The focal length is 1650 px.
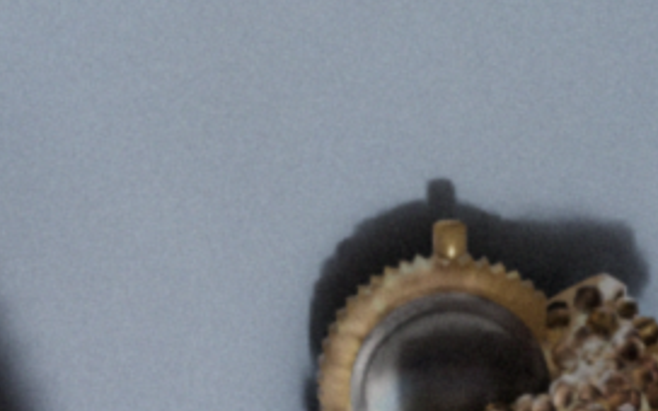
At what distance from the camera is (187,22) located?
17.0 centimetres

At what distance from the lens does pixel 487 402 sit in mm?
171

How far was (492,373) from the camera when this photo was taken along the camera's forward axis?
0.559 feet

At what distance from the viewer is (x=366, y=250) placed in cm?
17.6

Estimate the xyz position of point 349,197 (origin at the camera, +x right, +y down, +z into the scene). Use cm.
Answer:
(0.2, -0.1, 17.5)

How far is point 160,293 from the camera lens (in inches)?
6.96

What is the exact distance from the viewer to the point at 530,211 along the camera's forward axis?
176 mm

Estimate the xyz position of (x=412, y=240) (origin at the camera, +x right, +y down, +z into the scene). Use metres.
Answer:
(0.009, 0.004, 0.176)

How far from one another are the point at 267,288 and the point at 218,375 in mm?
11

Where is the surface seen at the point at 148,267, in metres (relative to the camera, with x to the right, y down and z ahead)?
(-0.019, 0.007, 0.176)

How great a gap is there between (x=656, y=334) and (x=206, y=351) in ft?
0.155

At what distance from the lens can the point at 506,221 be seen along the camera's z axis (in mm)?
176

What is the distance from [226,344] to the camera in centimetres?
17.8

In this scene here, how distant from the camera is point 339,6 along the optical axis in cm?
17.0

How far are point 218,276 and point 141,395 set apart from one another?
0.63 inches

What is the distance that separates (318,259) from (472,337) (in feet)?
0.062
